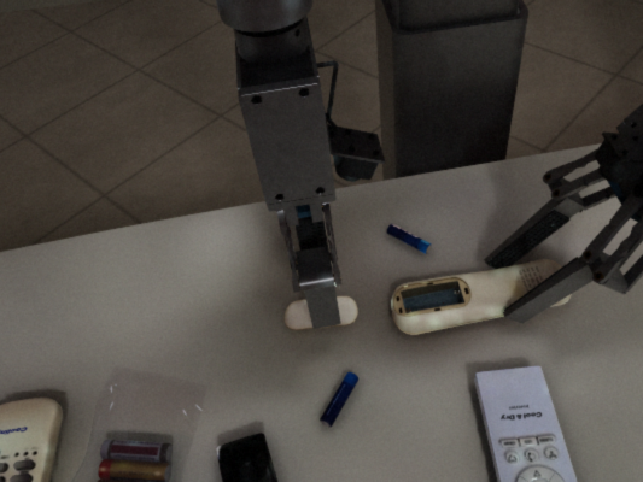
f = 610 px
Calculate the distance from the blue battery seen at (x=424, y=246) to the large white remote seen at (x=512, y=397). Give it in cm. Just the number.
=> 15.9
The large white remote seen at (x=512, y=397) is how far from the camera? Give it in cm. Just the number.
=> 43.0
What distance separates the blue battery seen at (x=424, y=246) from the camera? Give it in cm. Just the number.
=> 53.9
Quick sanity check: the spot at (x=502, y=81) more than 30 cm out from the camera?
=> Yes
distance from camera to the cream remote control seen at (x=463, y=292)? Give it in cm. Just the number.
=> 49.1
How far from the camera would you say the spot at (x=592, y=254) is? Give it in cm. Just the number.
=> 41.8
